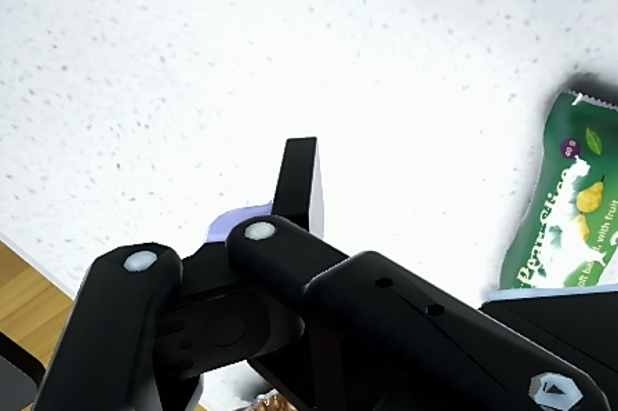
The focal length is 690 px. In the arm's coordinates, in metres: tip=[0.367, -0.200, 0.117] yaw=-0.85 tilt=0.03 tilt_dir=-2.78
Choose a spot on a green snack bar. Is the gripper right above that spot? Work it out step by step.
Green snack bar: at (593, 213)
Going straight down, the gripper lands at: (443, 17)
Gap right in the picture ~ 0.058 m
Gap up in the picture ~ -0.078 m
Picture right, in the arm's axes = (cos(yaw), sin(yaw)) = (cos(-0.85), sin(-0.85)) = (0.660, -0.751)
Picture up, in the arm's axes = (-sin(yaw), cos(yaw)) = (0.751, 0.660)
Move = gap right * picture right + gap up * picture up = 0.058 * (0.660, -0.751) + (-0.078) * (0.751, 0.660) = (-0.020, -0.095) m
Target = tip + move = (0.367, -0.200) + (-0.020, -0.095) = (0.347, -0.295) m
Length of the move = sqrt((-0.020)**2 + (-0.095)**2) = 0.097 m
Lined up (within 0.02 m)? 0.097 >= 0.02, so no
